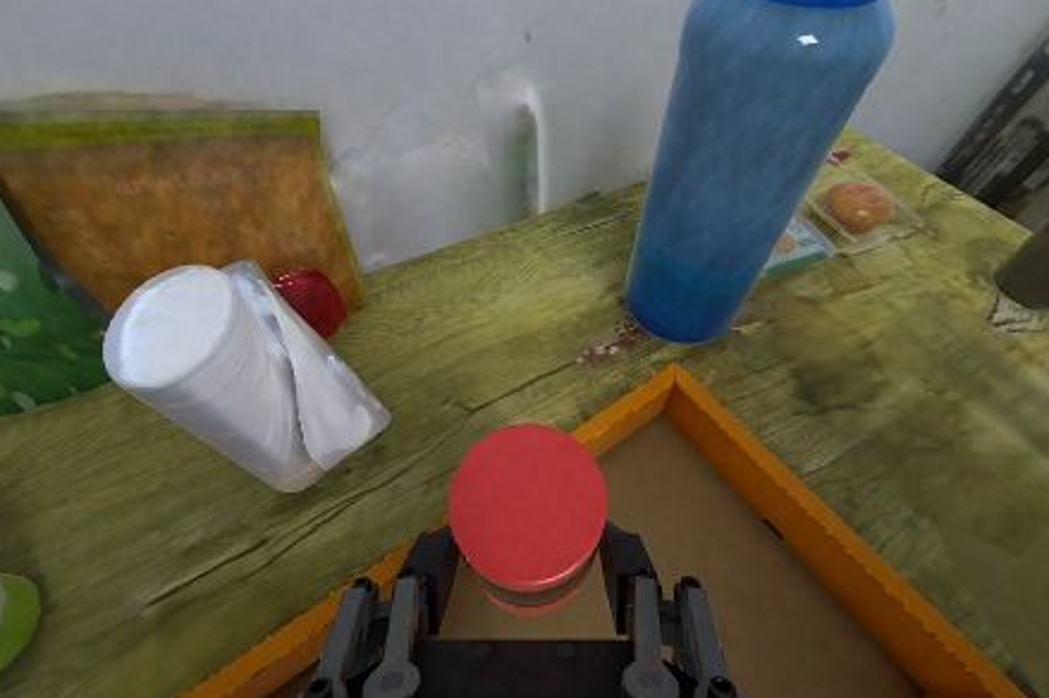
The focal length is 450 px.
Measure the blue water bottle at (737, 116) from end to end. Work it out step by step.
Actual size ≈ 23.1 cm
Opposite edges: (628, 306), (801, 7)
Apparent size = √((801 - 628)² + (306 - 7)²) = 345 px
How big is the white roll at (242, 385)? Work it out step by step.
Actual size ≈ 16.3 cm
Opposite edges: (148, 280), (322, 475)
Apparent size = √((322 - 148)² + (475 - 280)²) = 261 px
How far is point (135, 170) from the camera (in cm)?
30.0
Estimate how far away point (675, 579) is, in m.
0.293
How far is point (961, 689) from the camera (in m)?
0.235
